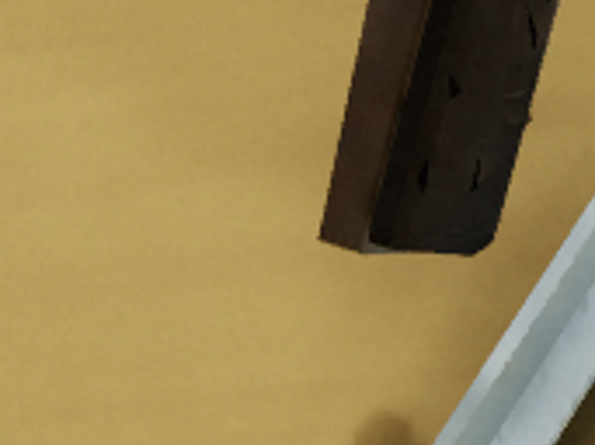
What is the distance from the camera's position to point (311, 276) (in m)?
0.508

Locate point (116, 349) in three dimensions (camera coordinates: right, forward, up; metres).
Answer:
(-0.016, 0.504, -0.011)

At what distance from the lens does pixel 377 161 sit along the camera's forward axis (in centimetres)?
47.4

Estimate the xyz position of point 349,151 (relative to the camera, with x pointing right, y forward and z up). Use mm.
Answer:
(4, 475, 6)

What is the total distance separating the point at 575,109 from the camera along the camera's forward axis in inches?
20.44

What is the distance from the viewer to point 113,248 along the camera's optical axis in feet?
1.681

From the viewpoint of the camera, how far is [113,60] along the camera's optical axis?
0.528m

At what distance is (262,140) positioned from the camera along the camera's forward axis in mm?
520

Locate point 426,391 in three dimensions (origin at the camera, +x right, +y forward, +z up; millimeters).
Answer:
(11, 498, -15)

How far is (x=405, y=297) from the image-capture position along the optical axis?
506 mm

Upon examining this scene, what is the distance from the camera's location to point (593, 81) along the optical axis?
521 mm

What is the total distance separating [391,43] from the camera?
1.552ft
